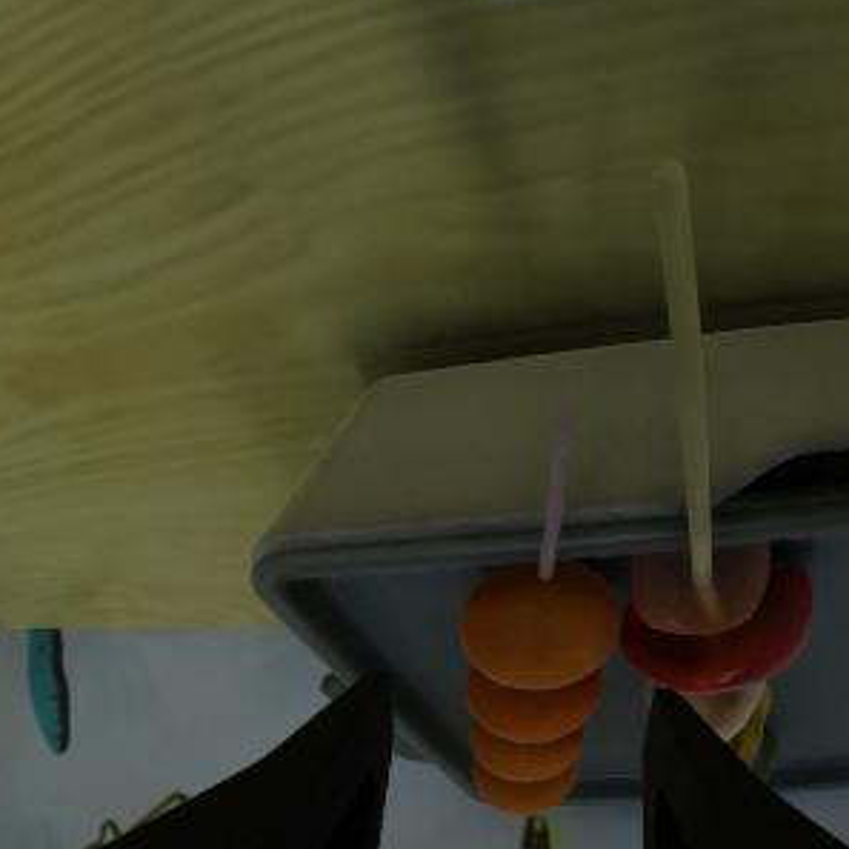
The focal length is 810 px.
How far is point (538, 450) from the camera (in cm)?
15.8
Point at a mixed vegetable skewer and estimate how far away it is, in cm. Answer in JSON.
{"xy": [704, 618], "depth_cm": 14.2}
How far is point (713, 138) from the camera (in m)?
0.154
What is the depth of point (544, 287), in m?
0.191
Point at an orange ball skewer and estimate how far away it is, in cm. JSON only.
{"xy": [521, 630], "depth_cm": 14.5}
